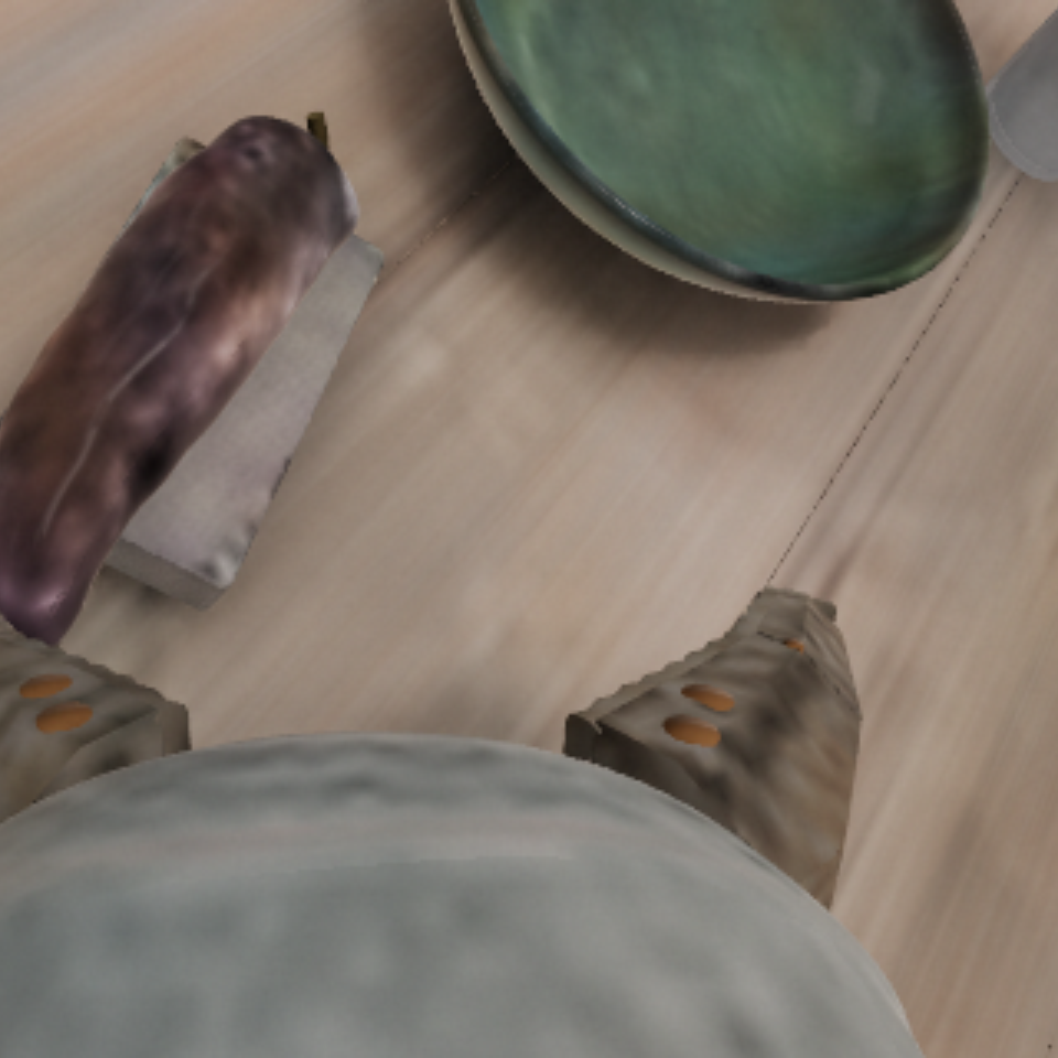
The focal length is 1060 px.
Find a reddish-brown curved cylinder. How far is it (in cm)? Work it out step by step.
Location: (147, 378)
Endpoints: (72, 304), (220, 409)
Span in pixels = √((220 - 72)² + (409 - 304)²) = 181 px
Physical span ≈ 3.8 cm
Depth = focal length × physical span / span in pixels = 1060 × 3.8 / 181 = 22.3 cm
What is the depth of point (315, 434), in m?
0.289
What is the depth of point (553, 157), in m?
0.287
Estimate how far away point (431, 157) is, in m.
0.334
